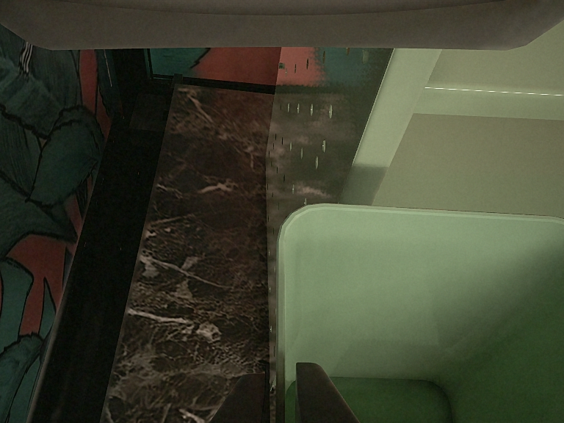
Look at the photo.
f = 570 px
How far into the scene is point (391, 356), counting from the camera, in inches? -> Around 7 in
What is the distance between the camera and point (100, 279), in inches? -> Around 18 in
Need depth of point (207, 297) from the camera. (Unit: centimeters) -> Around 41 cm
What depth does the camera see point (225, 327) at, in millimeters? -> Around 398 mm
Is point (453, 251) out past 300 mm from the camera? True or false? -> False
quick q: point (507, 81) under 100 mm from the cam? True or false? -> False
